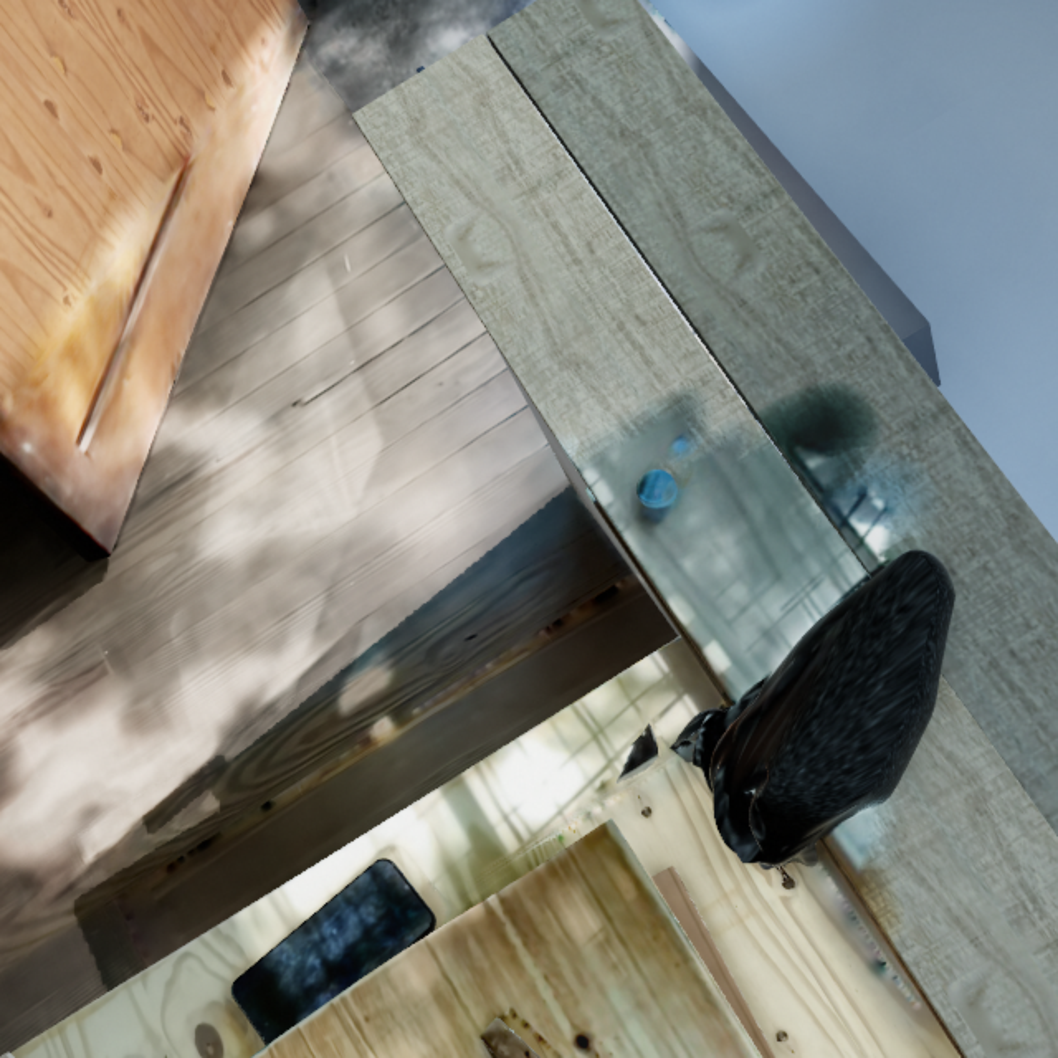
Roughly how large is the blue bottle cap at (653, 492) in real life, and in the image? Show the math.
Physical span ≈ 3.2 cm
Opposite edges: (642, 504), (670, 475)
Apparent span = √((670 - 642)² + (504 - 475)²) = 40 px
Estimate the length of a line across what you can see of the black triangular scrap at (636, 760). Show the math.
Physical span ≈ 4.6 cm
Opposite edges: (619, 783), (656, 736)
Apparent span = √((656 - 619)² + (783 - 736)²) = 60 px
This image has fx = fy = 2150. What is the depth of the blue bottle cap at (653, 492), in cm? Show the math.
Depth = focal length · physical span / apparent span = 2150 · 3.2 / 40 = 172.0 cm
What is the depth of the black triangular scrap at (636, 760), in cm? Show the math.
Depth = focal length · physical span / apparent span = 2150 · 4.6 / 60 = 164.8 cm
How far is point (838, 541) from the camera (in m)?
1.68
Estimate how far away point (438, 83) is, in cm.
196.5
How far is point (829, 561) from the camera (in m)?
1.67
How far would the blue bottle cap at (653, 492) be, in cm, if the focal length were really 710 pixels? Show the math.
Depth = focal length · physical span / apparent span = 710 · 3.2 / 40 = 56.8 cm
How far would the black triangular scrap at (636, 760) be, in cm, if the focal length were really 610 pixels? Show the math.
Depth = focal length · physical span / apparent span = 610 · 4.6 / 60 = 46.8 cm
